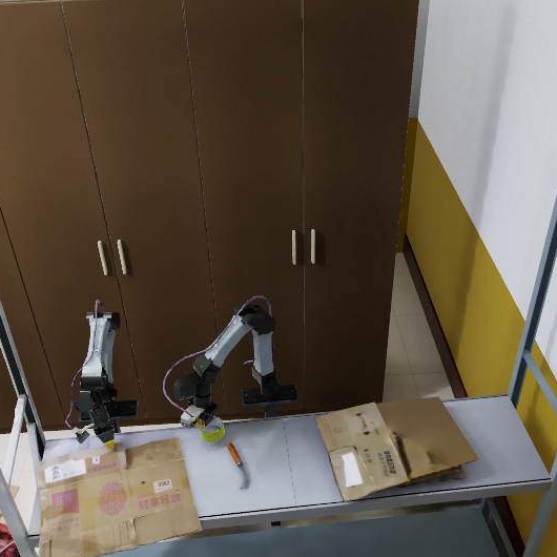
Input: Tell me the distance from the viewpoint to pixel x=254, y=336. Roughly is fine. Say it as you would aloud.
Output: Two hundred forty-one centimetres.
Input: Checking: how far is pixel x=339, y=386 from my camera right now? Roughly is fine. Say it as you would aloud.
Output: Three hundred forty-five centimetres.
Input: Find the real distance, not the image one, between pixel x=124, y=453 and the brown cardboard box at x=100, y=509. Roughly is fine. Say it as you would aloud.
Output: Twenty-one centimetres.
